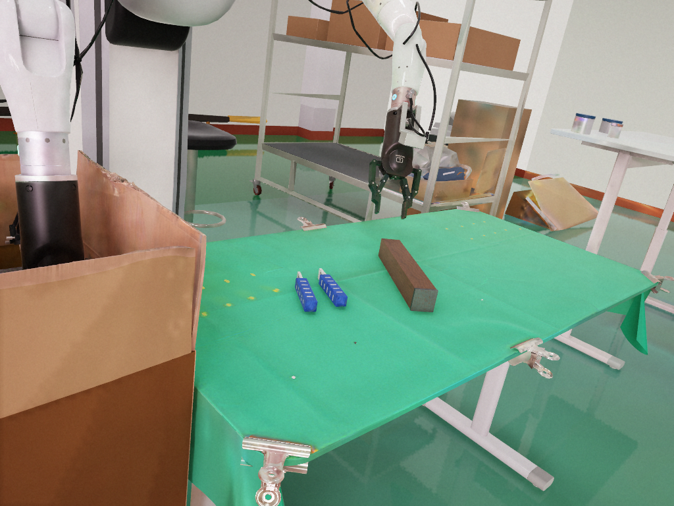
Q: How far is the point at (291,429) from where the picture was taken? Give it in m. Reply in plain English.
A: 0.613 m or so.
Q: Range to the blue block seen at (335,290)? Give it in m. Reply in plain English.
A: Roughly 0.931 m.
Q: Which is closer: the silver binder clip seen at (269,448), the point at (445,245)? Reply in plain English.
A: Going with the silver binder clip seen at (269,448).
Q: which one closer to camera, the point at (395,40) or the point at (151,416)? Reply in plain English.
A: the point at (151,416)
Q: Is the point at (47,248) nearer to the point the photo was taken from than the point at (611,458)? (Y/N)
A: Y
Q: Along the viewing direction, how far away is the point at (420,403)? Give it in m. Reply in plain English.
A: 0.705 m from the camera.
